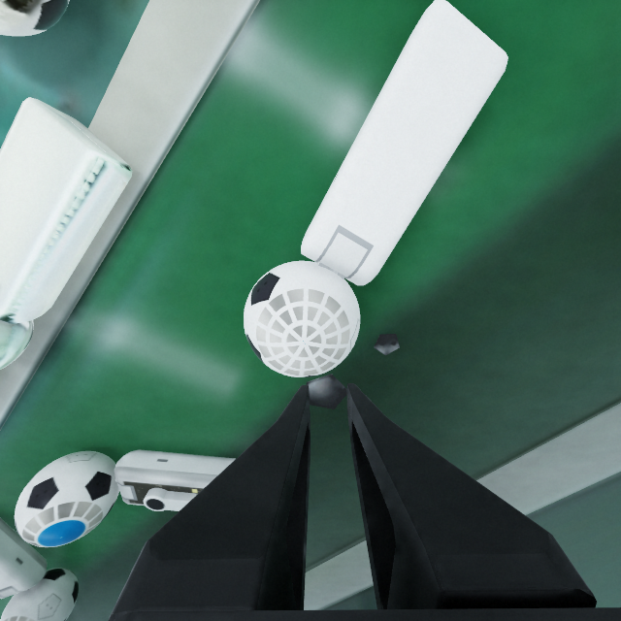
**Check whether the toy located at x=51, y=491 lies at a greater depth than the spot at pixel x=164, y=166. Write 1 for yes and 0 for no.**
1

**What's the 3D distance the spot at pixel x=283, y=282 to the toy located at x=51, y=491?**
Roughly 238 mm.

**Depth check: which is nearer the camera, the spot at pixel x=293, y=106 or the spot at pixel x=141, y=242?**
The spot at pixel x=293, y=106.

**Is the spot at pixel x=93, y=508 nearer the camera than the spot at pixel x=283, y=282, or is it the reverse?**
The spot at pixel x=283, y=282.

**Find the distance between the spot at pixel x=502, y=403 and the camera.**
Roughly 216 mm.

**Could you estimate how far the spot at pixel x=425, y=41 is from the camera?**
Roughly 103 mm.

